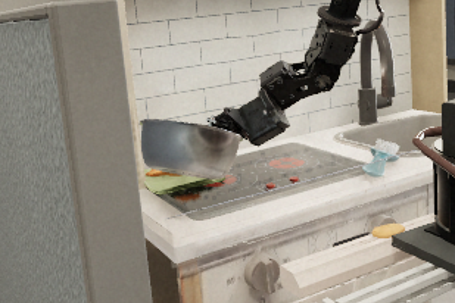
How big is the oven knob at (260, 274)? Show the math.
True size ≈ 4.1 cm
Edge pixels: (256, 291), (267, 254)
Size in the image = √((267 − 256)² + (291 − 254)²) = 39 px
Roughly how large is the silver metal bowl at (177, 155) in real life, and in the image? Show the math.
True size ≈ 10.6 cm
Edge pixels: (141, 141), (235, 156)
Size in the image = √((235 − 141)² + (156 − 141)²) = 95 px
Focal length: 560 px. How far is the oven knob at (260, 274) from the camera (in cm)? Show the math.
Distance = focal length × true size ÷ size in the image = 560 × 4.1 ÷ 39 = 58.9 cm
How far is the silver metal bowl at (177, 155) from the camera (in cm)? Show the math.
Distance = focal length × true size ÷ size in the image = 560 × 10.6 ÷ 95 = 62.5 cm
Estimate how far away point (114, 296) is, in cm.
39.1
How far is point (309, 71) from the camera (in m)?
0.627
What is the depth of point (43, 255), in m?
0.568
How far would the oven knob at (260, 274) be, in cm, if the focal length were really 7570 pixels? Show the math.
Distance = focal length × true size ÷ size in the image = 7570 × 4.1 ÷ 39 = 795.8 cm
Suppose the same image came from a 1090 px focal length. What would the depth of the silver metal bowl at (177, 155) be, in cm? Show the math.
Distance = focal length × true size ÷ size in the image = 1090 × 10.6 ÷ 95 = 121.6 cm
